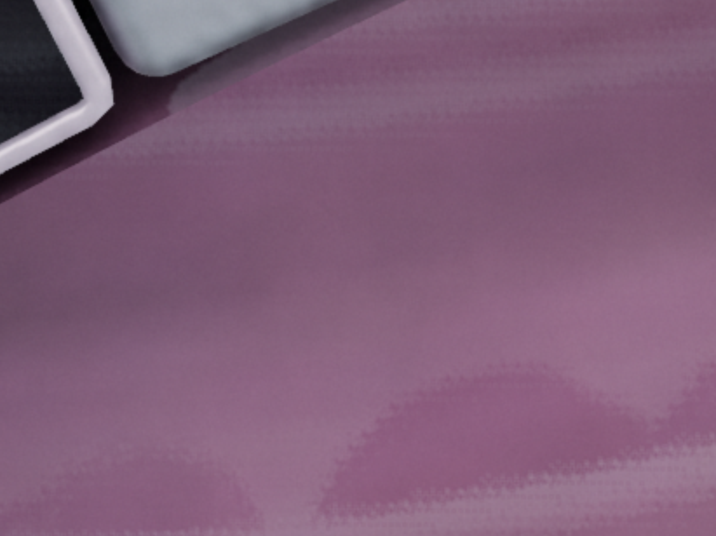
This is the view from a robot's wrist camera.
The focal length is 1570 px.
What's the camera's distance to the point at (189, 54)? A rough figure will do. 14 cm
Find the real distance, not the image one, between the point at (68, 173) and the point at (532, 136). A rough figure will do. 4 cm
Check whether the distance from the camera to the point at (643, 260) exceeds 30 cm. True or false? false
Is the point at (532, 136) more than 8.3 cm from where the picture was taken? True or false? true
How long would a straight line from the point at (641, 242) to the point at (265, 284) be? A rough figure will do. 4 cm
